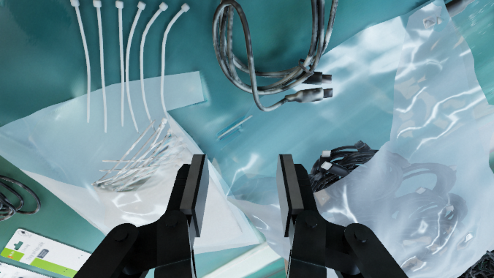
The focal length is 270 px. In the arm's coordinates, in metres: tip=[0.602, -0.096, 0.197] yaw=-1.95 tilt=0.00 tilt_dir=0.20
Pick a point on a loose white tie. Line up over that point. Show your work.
Loose white tie: pixel (164, 5)
Where the gripper would land: (243, 76)
Error right in the image ≈ -0.059 m
Error up in the image ≈ 0.061 m
Image right, in the arm's axes = (cos(yaw), sin(yaw)) = (cos(-1.95), sin(-1.95)) = (-0.370, -0.929)
Image up, in the arm's axes = (-sin(yaw), cos(yaw)) = (0.929, -0.370)
Move = error right × image right + error up × image up = -0.059 × (-0.370, -0.929) + 0.061 × (0.929, -0.370) = (0.078, 0.032) m
New position = tip + move = (0.602, -0.096) + (0.078, 0.032) = (0.680, -0.064) m
Distance to move = √(0.078² + 0.032²) = 0.084 m
Lined up before moving (within 0.02 m)? 0.084 ≥ 0.02, so no
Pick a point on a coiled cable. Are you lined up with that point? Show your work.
Coiled cable: pixel (304, 74)
Where the gripper would land: (243, 76)
Error right in the image ≈ 0.049 m
Error up in the image ≈ 0.013 m
Image right, in the arm's axes = (cos(yaw), sin(yaw)) = (cos(-1.95), sin(-1.95)) = (-0.370, -0.929)
Image up, in the arm's axes = (-sin(yaw), cos(yaw)) = (0.929, -0.370)
Move = error right × image right + error up × image up = 0.049 × (-0.370, -0.929) + 0.013 × (0.929, -0.370) = (-0.006, -0.050) m
New position = tip + move = (0.602, -0.096) + (-0.006, -0.050) = (0.596, -0.146) m
Distance to move = √((-0.006)² + (-0.050)²) = 0.050 m
Lined up (within 0.02 m)? 0.050 ≥ 0.02, so no
